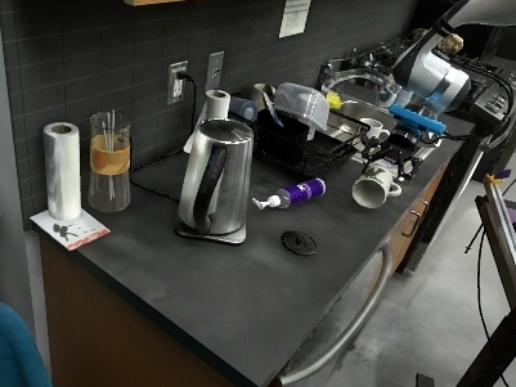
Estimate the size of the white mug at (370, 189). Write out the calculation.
Real size: about 11.0 cm
Edges: (355, 200), (392, 175)
Size in pixels = sqrt((392 - 355)^2 + (200 - 175)^2) = 45 px
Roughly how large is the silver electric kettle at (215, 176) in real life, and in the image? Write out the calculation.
Real size: about 25.1 cm
Edges: (209, 234), (223, 118)
Size in pixels = sqrt((223 - 209)^2 + (234 - 118)^2) = 117 px
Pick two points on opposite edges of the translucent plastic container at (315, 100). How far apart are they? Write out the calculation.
Real size: about 17.6 cm
Edges: (276, 89), (328, 116)
Size in pixels = sqrt((328 - 276)^2 + (116 - 89)^2) = 59 px
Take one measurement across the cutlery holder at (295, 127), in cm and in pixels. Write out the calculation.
Real size: about 12.2 cm
Edges: (270, 155), (289, 115)
Size in pixels = sqrt((289 - 270)^2 + (155 - 115)^2) = 44 px
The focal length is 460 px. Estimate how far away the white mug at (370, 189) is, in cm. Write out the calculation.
Depth = focal length * real size / size in pixels = 460 * 11.0 / 45 = 112.4 cm
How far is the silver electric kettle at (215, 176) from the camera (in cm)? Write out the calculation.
Depth = focal length * real size / size in pixels = 460 * 25.1 / 117 = 98.7 cm
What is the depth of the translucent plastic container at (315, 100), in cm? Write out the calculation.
Depth = focal length * real size / size in pixels = 460 * 17.6 / 59 = 137.2 cm
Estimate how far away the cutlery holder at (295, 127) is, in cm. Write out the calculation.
Depth = focal length * real size / size in pixels = 460 * 12.2 / 44 = 127.5 cm
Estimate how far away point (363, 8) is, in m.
2.03
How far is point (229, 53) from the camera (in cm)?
135.0
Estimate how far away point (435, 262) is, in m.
2.47
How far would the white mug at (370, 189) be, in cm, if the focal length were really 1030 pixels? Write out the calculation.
Depth = focal length * real size / size in pixels = 1030 * 11.0 / 45 = 251.8 cm
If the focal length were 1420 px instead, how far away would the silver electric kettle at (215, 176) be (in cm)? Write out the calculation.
Depth = focal length * real size / size in pixels = 1420 * 25.1 / 117 = 304.6 cm
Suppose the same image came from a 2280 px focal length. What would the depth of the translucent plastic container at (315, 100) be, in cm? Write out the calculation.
Depth = focal length * real size / size in pixels = 2280 * 17.6 / 59 = 680.1 cm
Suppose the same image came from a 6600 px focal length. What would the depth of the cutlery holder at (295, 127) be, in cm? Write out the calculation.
Depth = focal length * real size / size in pixels = 6600 * 12.2 / 44 = 1830.0 cm
